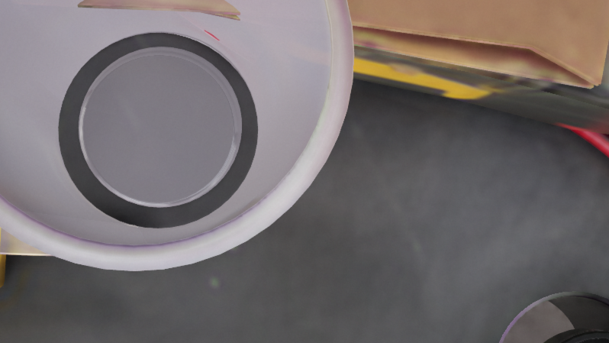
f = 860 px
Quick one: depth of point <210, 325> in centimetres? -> Roughly 23 centimeters.
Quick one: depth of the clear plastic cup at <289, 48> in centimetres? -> Roughly 17 centimeters.
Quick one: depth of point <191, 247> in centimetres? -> Roughly 13 centimeters.
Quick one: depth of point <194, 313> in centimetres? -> Roughly 23 centimeters.
